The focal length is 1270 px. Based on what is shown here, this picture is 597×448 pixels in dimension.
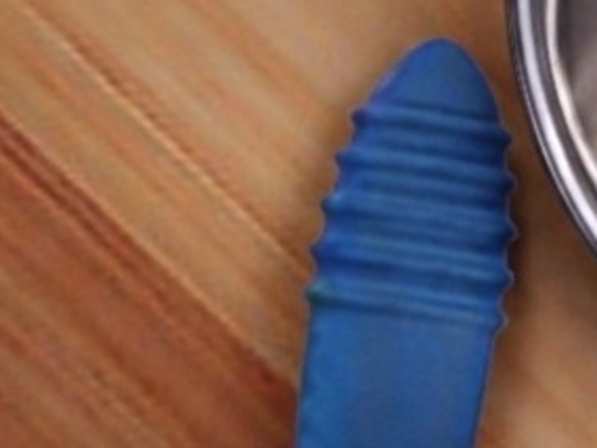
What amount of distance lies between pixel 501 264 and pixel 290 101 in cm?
3.6

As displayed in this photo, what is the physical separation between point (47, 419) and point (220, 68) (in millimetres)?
52

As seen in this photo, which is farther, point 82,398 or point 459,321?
point 82,398

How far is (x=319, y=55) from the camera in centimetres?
16.7

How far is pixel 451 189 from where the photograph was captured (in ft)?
0.50

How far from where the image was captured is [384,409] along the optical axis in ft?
0.49

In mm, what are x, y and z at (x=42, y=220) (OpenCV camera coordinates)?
(-33, 0, 171)

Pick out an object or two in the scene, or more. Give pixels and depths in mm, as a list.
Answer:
- spoon (430, 285): 152 mm

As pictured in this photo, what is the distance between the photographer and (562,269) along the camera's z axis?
0.544 feet

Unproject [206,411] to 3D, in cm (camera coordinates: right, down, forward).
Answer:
(-1.2, 2.5, 17.0)

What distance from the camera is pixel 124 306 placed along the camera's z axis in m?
0.17

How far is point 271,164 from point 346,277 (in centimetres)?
2.3

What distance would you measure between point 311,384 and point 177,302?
0.03 meters

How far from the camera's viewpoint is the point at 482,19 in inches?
6.52

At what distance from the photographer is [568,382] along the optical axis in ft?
0.55

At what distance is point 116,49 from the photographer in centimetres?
16.9
